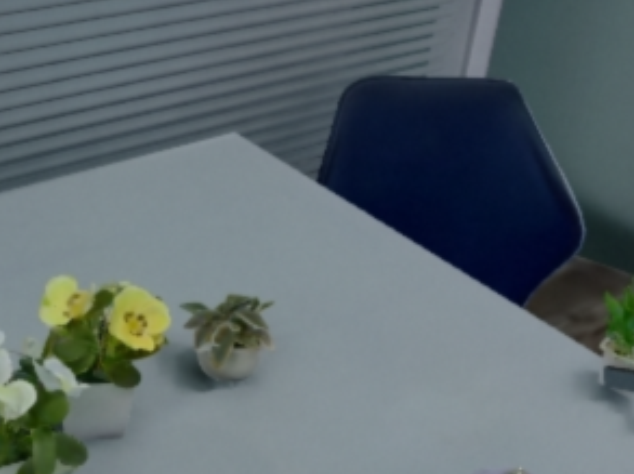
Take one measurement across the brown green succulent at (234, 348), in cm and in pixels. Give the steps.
Real size ≈ 8.4 cm
Opposite edges: (225, 297), (241, 380)
Apparent size = √((241 - 225)² + (380 - 297)²) = 85 px
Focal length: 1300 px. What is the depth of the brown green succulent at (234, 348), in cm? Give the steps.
Depth = focal length × real size / apparent size = 1300 × 8.4 / 85 = 128.5 cm
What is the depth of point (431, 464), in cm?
123.4
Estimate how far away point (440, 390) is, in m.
1.337
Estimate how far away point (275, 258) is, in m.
1.503
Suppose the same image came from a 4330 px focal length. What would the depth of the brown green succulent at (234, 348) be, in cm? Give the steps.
Depth = focal length × real size / apparent size = 4330 × 8.4 / 85 = 427.9 cm
